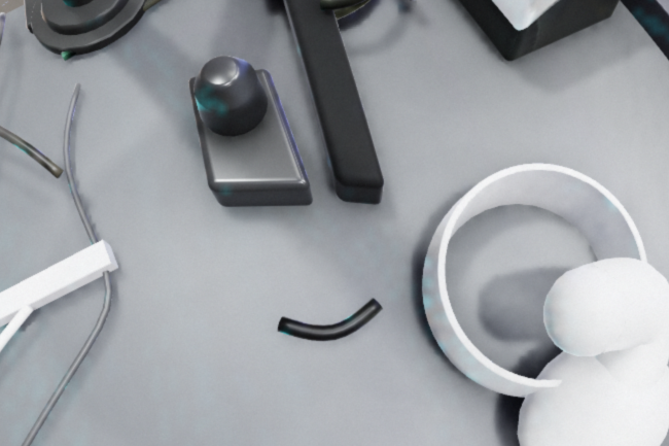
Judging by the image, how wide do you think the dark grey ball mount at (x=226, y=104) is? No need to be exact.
Approx. 3 cm.
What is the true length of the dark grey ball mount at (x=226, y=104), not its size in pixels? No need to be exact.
Approx. 6 cm.
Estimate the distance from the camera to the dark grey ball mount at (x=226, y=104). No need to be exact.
Approx. 19 cm.
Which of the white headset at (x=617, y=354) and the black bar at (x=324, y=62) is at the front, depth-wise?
The white headset.
